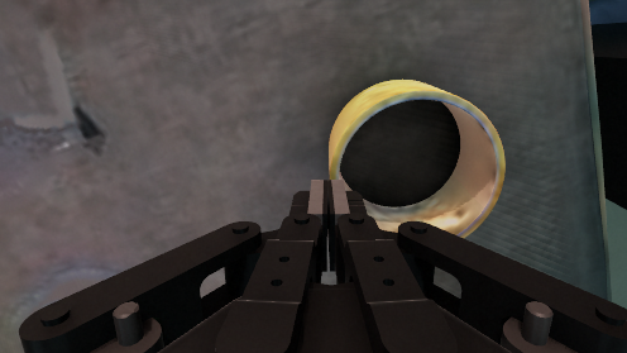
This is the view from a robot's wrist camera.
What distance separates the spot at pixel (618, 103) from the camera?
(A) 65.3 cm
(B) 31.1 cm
B
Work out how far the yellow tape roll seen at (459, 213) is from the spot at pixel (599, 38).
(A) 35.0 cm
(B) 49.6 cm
A
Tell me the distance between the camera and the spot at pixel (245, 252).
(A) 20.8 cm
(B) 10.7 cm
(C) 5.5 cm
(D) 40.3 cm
B
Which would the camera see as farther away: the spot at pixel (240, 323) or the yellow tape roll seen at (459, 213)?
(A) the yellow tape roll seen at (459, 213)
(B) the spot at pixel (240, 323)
A
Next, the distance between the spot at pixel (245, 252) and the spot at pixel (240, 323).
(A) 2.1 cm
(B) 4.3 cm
B
